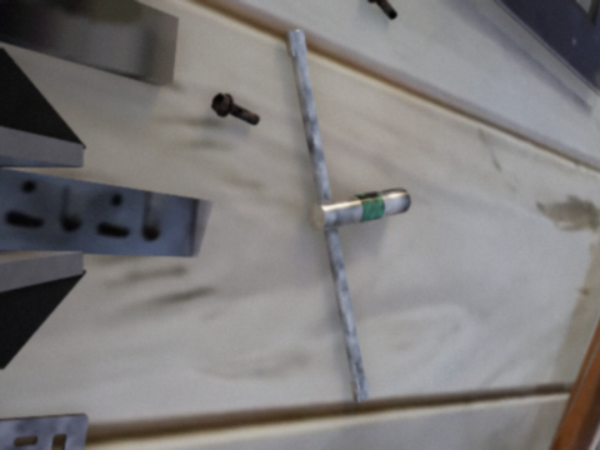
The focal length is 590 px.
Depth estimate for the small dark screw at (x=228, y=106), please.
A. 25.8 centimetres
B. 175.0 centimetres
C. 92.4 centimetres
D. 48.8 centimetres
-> A. 25.8 centimetres
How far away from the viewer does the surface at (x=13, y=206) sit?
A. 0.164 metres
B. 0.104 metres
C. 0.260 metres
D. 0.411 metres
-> A. 0.164 metres
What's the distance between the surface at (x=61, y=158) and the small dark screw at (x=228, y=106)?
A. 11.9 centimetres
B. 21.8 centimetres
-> A. 11.9 centimetres
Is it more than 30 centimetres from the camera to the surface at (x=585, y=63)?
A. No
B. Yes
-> B. Yes
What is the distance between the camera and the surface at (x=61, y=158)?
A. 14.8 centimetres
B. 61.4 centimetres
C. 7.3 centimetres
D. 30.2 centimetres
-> A. 14.8 centimetres
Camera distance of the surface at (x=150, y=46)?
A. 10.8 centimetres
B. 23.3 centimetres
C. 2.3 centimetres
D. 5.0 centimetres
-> B. 23.3 centimetres
